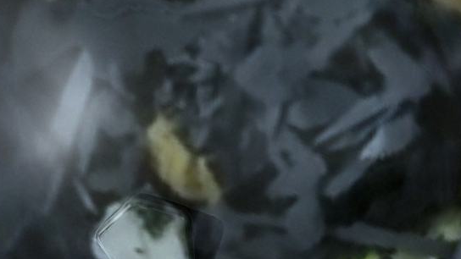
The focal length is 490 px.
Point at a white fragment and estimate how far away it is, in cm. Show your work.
Position in the image: (147, 220)
Edge pixels: (95, 235), (193, 232)
Span in pixels = sqrt((193 - 95)^2 + (235 - 232)^2) = 98 px
Physical span: about 1.9 cm
Distance = focal length * physical span / span in pixels = 490 * 1.9 / 98 = 9.5 cm
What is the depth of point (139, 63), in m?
0.098
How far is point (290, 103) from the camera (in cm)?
9.8
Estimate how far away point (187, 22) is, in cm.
9.8
